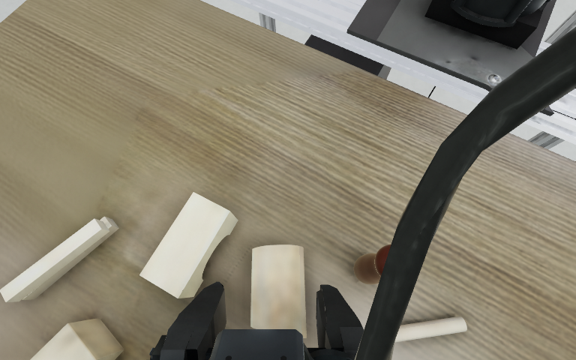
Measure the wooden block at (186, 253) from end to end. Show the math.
True size ≈ 6.0 cm
Endpoints: (164, 290), (216, 204)
Size in pixels = sqrt((216 - 164)^2 + (290 - 204)^2) = 100 px
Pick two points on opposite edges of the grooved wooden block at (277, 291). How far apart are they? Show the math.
True size ≈ 3.3 cm
Endpoints: (251, 291), (305, 291)
Size in pixels = 305 - 251 = 54 px
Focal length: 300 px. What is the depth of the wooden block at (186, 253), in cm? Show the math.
Depth = focal length * true size / size in pixels = 300 * 6.0 / 100 = 18.0 cm
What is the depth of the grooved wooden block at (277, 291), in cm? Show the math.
Depth = focal length * true size / size in pixels = 300 * 3.3 / 54 = 18.3 cm
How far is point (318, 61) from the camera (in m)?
0.27
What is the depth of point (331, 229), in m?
0.21
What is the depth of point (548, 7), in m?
0.28
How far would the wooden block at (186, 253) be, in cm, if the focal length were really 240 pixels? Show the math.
Depth = focal length * true size / size in pixels = 240 * 6.0 / 100 = 14.4 cm
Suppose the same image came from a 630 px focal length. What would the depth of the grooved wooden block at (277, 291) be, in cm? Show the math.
Depth = focal length * true size / size in pixels = 630 * 3.3 / 54 = 38.5 cm
